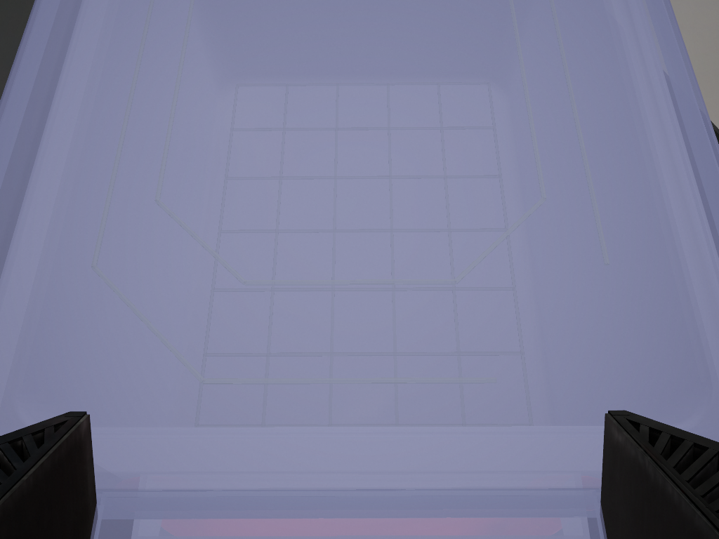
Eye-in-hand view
- what is distance of the spot at column 666, row 518 to the camera
- 84 millimetres
- Identify whichever of the spot at column 8, row 493 and the spot at column 83, row 515 lies farther from the camera.
- the spot at column 83, row 515
- How far into the scene is the spot at column 41, row 482, counting from the camera?
- 89 millimetres
